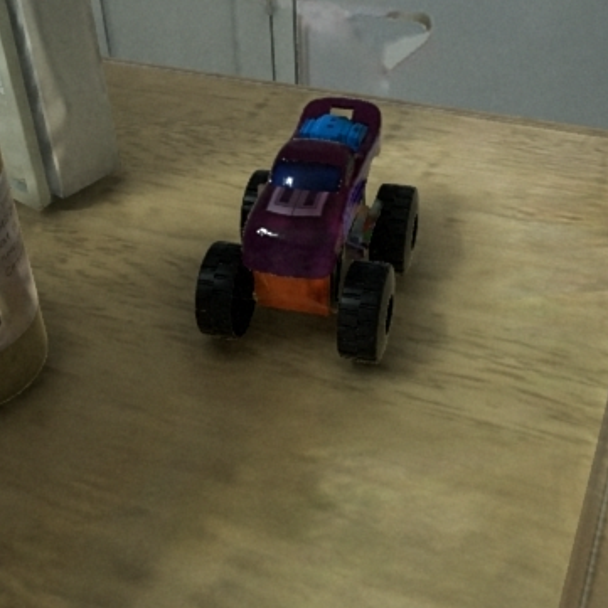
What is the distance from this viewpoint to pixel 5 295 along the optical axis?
9.56 inches

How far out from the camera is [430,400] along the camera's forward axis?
0.257 meters

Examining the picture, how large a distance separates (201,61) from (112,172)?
46.40 inches

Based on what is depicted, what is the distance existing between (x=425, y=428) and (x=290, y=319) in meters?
0.056

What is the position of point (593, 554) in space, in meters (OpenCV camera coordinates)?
(0.064, 0.055, 0.221)

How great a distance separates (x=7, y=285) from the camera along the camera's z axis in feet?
0.795

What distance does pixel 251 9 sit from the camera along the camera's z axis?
1382 mm

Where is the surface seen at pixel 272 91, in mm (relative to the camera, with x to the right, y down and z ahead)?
(-13, -89, 401)

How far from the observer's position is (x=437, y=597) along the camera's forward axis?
21.1 centimetres

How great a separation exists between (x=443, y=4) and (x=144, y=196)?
1.004 meters

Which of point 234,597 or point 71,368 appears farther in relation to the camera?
point 71,368

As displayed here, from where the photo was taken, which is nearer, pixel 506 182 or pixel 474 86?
pixel 506 182

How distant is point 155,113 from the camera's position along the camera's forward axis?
389 mm

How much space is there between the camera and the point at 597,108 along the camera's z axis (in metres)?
1.257

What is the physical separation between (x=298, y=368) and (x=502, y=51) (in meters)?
1.080

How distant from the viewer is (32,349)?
10.21 inches

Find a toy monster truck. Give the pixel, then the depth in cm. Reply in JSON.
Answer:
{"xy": [315, 211], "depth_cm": 25.0}

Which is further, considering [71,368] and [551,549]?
[71,368]
